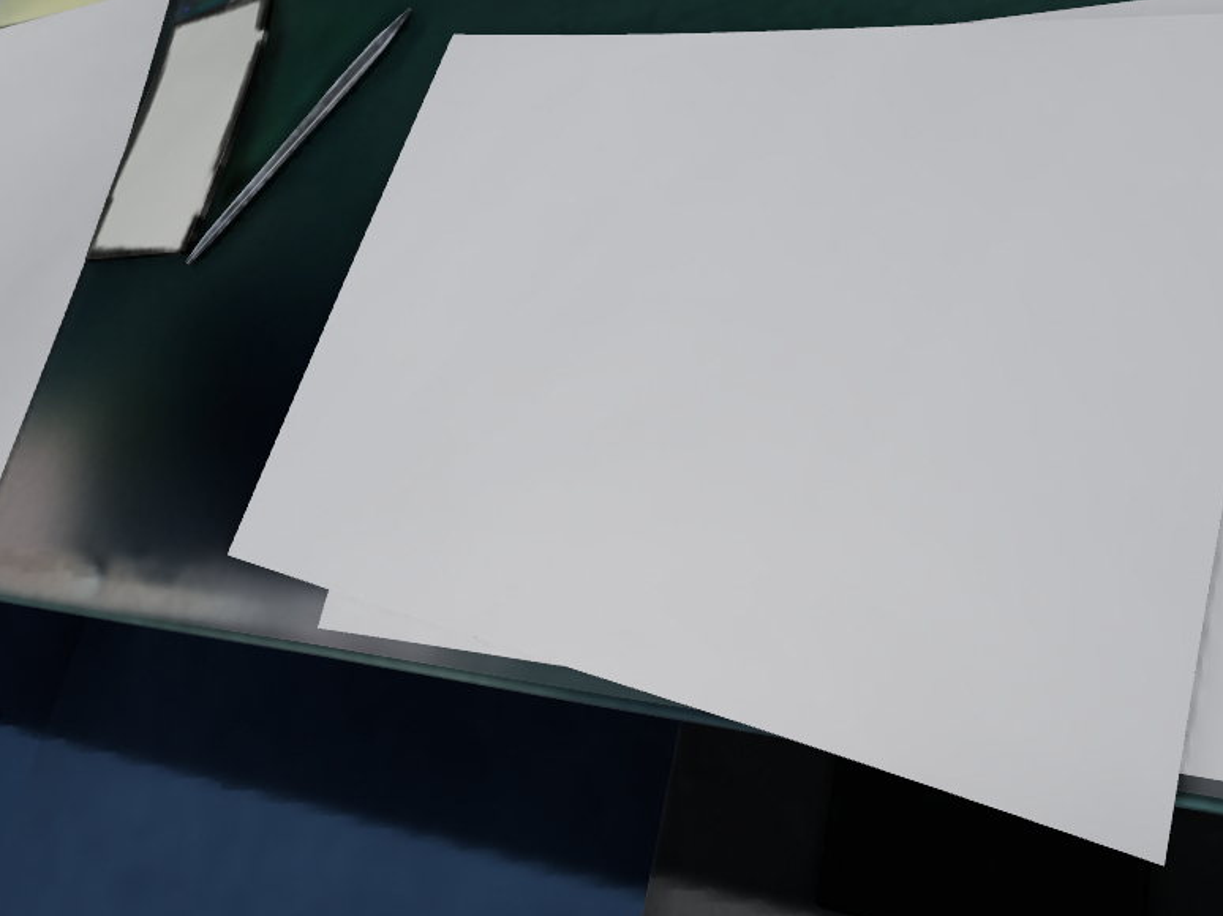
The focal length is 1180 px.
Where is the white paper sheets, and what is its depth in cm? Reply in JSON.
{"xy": [1023, 262], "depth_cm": 30.9}
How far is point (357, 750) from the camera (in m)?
1.234
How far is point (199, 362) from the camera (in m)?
0.454
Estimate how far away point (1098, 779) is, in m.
0.251
